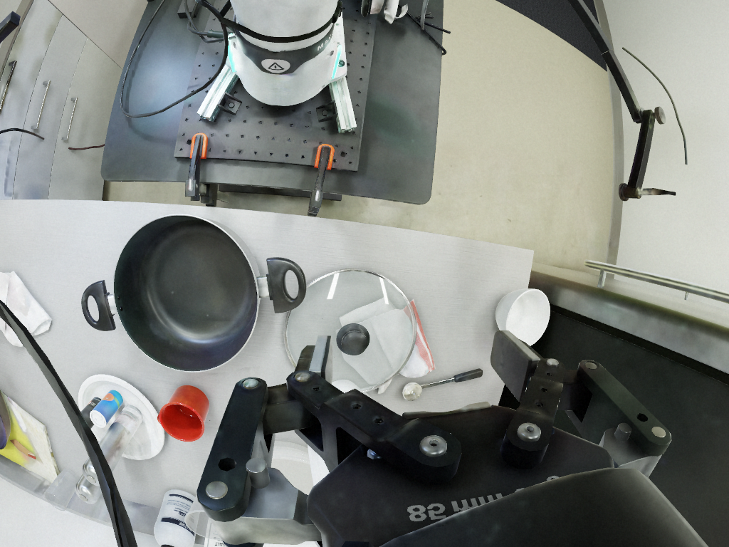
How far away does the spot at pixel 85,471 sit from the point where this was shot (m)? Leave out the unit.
0.296

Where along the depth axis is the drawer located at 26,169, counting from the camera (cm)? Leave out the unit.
54.8

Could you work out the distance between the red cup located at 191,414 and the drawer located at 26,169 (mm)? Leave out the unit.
967

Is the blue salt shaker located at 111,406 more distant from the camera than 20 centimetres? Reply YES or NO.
YES.

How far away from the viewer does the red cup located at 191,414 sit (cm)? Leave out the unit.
53.9

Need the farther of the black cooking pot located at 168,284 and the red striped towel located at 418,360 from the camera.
red striped towel

